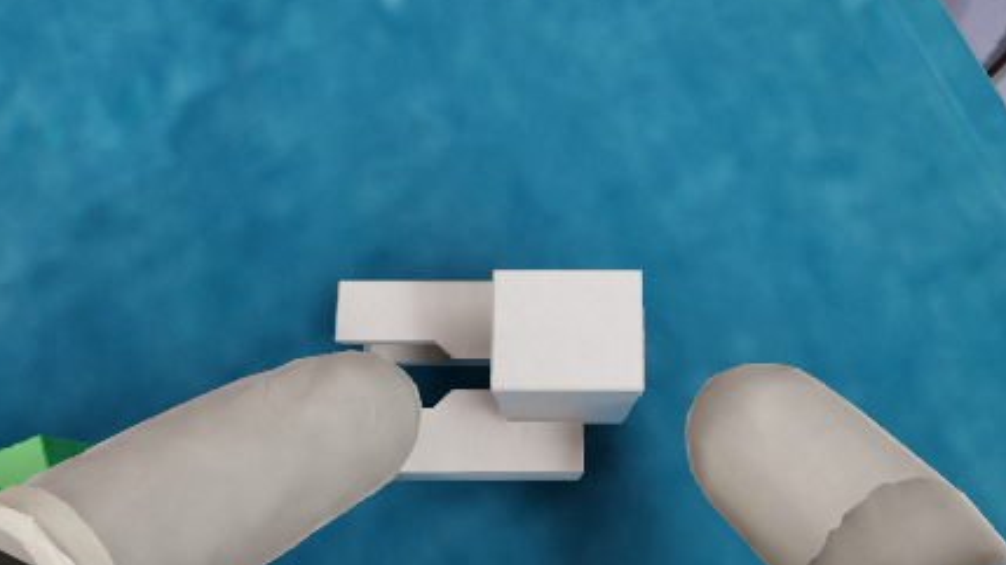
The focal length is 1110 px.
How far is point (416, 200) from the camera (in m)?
0.206
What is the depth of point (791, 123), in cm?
21.1
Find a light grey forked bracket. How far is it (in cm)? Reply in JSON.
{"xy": [561, 348], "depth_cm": 12.7}
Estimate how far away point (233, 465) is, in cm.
10.1
